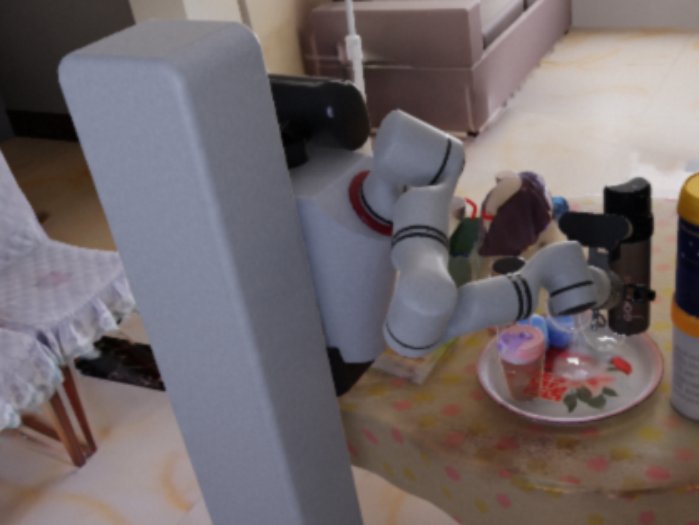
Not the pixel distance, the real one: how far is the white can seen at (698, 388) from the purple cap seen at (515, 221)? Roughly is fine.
51 cm
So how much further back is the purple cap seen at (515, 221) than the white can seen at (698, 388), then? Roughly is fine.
37 cm
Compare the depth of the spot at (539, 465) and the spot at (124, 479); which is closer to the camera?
the spot at (539, 465)
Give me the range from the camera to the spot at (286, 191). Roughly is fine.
115 cm
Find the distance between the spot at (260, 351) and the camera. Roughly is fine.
115 cm
